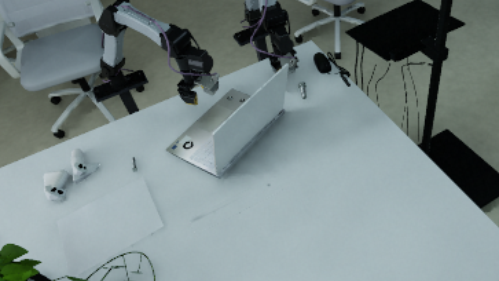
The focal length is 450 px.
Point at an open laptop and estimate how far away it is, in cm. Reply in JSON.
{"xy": [230, 130], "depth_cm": 136.7}
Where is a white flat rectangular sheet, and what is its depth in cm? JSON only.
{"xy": [101, 223], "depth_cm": 141.3}
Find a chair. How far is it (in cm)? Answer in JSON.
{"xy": [47, 0], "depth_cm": 260.0}
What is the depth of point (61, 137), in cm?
274.8
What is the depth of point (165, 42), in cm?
145.0
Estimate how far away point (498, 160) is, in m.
2.367
